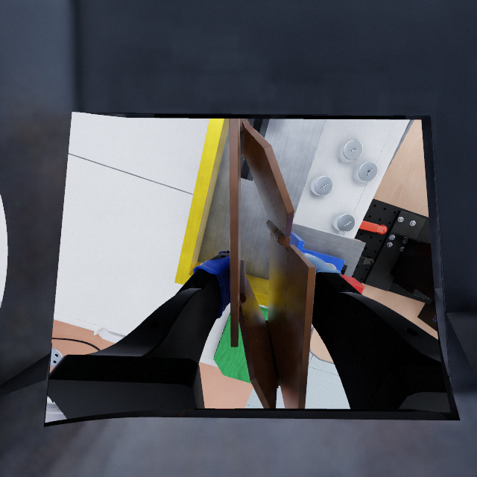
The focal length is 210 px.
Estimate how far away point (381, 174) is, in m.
0.278
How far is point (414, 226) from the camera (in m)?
0.468
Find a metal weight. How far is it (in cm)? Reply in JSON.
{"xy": [346, 219], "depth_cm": 27.7}
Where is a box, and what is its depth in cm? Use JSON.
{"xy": [285, 331], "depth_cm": 11.8}
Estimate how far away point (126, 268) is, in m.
0.317
